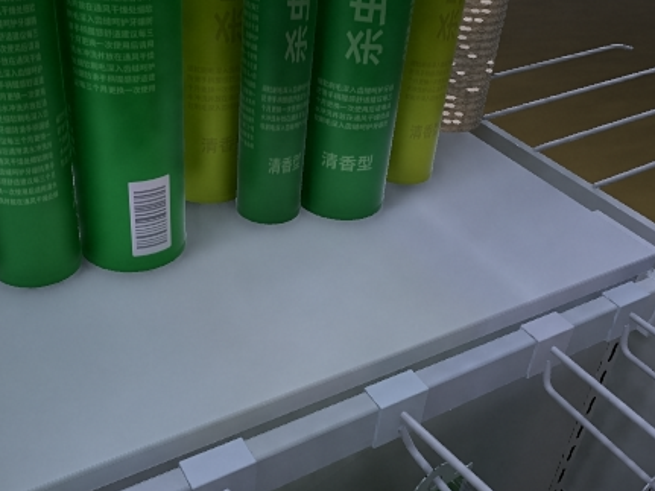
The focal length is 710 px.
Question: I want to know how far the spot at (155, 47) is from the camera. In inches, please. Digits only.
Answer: 13.8

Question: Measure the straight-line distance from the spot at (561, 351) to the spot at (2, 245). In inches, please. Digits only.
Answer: 12.8

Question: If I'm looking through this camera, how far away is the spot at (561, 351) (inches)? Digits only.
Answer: 17.2

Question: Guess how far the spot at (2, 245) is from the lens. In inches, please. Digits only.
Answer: 15.1

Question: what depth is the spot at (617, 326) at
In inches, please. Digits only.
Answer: 18.7

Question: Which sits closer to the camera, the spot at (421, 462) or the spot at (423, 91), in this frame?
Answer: spot at (421, 462)

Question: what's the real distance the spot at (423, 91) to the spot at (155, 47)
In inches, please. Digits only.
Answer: 8.2

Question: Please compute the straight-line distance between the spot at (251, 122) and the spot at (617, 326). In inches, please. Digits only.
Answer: 10.9

